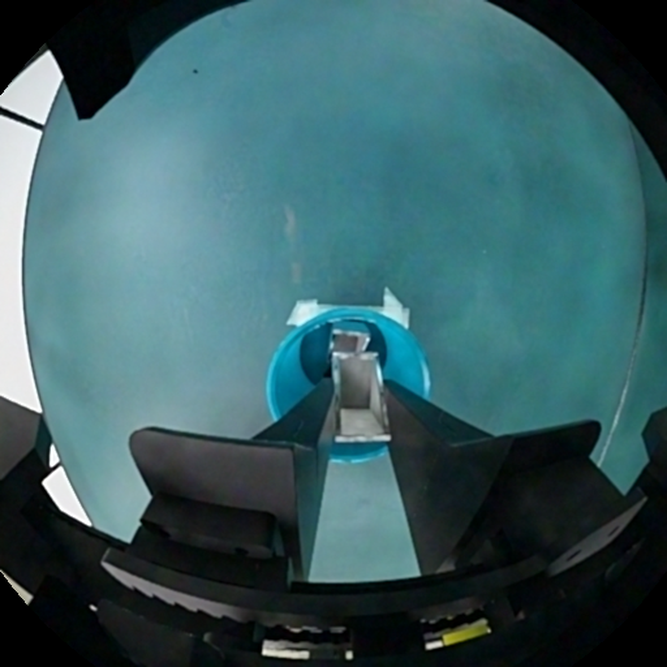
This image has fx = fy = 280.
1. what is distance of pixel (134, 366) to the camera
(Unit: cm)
approximately 17.9 centimeters
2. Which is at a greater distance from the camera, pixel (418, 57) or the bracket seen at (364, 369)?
pixel (418, 57)
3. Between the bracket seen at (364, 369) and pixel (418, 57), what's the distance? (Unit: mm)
approximately 236 millimeters
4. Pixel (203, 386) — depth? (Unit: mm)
approximately 183 millimeters
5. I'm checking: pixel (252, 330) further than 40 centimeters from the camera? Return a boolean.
false
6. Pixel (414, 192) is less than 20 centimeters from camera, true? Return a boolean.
true
